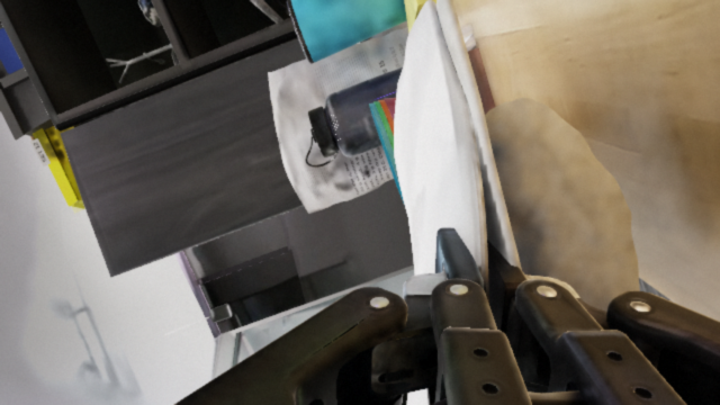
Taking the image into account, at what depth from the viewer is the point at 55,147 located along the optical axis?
4.897 ft

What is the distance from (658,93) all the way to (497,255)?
172 mm

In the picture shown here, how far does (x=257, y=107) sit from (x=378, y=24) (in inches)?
27.12

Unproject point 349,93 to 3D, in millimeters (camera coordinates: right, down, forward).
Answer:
(-14, -146, 724)

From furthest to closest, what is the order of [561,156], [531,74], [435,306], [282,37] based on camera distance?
[282,37]
[531,74]
[561,156]
[435,306]

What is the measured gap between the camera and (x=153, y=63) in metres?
1.76

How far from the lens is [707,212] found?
255mm

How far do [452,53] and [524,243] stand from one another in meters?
0.14

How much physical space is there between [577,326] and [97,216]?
4.759 feet

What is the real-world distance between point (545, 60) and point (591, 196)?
16.8 centimetres

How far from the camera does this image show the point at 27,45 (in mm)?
1351

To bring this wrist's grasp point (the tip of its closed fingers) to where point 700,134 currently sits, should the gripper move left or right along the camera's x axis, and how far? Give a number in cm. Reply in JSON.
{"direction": "right", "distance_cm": 11.9}

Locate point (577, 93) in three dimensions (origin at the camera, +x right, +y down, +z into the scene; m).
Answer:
(0.142, -0.071, 0.353)

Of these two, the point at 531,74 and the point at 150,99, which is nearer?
the point at 531,74

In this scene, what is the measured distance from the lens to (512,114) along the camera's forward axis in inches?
10.95

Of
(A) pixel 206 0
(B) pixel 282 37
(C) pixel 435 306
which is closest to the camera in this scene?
(C) pixel 435 306

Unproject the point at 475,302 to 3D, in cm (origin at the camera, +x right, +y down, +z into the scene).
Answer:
(2.5, 2.1, 11.6)

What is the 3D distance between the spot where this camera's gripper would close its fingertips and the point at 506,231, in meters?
0.03

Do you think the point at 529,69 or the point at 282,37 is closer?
the point at 529,69

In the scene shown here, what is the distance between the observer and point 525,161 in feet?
0.86

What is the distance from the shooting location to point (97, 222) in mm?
1371

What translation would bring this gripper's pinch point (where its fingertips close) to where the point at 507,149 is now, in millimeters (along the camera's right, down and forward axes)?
(41, -43, 101)

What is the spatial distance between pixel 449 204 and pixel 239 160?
122.9 cm

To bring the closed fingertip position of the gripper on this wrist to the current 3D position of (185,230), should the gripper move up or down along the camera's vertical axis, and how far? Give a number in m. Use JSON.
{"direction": "down", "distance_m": 0.053}

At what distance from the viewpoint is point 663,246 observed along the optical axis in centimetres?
31.0

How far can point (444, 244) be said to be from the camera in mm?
150

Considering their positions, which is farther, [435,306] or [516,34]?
[516,34]
